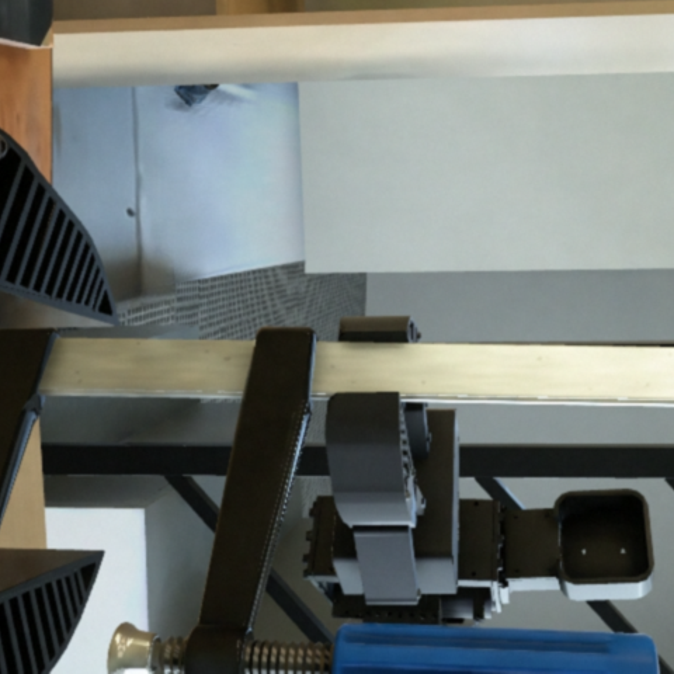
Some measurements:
[request] How should the TCP move, along its own three axes, to reach the point at (580, 655) (cm)?
[reply] Right 9.6cm; down 6.8cm; forward 13.9cm
[request] Tell me which way, left or right, the TCP should go for the point at (628, 660).
[reply] Right
[request] Tell me whether the jaws would still fall short of the point at (527, 671) once pushed 7cm along their axis.
[reply] Yes
[request] Should the end effector go left or right so it's aligned with the point at (527, 671)?
[reply] Right
[request] Does the hand have to go higher or lower in its camera image to point at the point at (628, 660)?
[reply] Down
[request] Would you say the end effector should go up or down, in its camera view, to point directly at the point at (527, 671)?
[reply] Down
[request] how far ahead along the gripper direction is the point at (628, 660)
I need it in cm.
[reply] 14.0cm
